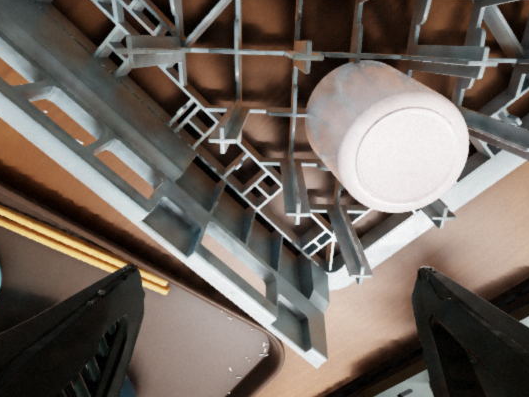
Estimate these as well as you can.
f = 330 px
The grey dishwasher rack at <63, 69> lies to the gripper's left.
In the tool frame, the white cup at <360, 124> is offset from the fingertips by four centimetres right, three centimetres up and seven centimetres forward.
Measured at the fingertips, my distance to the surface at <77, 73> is seventeen centimetres.
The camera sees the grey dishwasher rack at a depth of eighteen centimetres.
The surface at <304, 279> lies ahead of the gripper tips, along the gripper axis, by twelve centimetres.
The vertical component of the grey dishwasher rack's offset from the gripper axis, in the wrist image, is four centimetres up.
